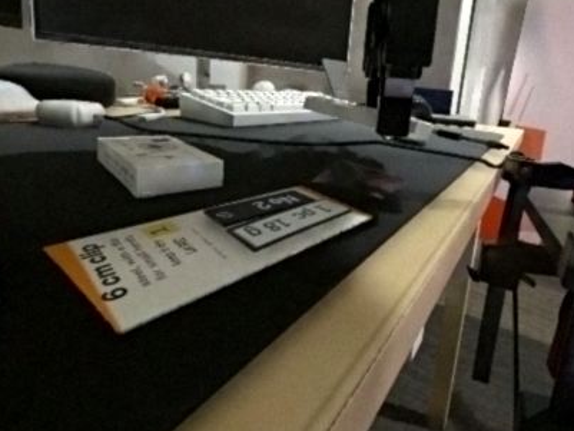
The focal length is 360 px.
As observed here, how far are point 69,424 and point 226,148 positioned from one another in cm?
27.0

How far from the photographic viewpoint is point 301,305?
0.387 ft

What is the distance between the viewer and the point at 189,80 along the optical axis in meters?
0.695

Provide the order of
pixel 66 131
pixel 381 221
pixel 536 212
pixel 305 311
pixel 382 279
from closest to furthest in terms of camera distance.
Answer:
pixel 305 311, pixel 382 279, pixel 381 221, pixel 536 212, pixel 66 131

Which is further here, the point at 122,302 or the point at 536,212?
the point at 536,212

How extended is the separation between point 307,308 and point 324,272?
0.066ft

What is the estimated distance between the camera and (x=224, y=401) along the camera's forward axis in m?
0.092

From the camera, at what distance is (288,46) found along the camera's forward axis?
836 mm

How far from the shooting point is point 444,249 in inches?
6.65

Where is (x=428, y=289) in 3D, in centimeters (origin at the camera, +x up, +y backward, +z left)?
(-2.7, -15.1, -5.8)

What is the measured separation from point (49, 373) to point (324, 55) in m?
0.943

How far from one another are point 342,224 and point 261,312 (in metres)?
0.063

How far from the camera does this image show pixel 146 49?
0.651 meters

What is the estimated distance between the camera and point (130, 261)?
0.437 ft

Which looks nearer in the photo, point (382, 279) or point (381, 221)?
point (382, 279)

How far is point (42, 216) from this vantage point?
6.62 inches

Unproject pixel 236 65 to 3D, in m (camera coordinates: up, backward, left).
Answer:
(0.525, -1.184, 0.168)
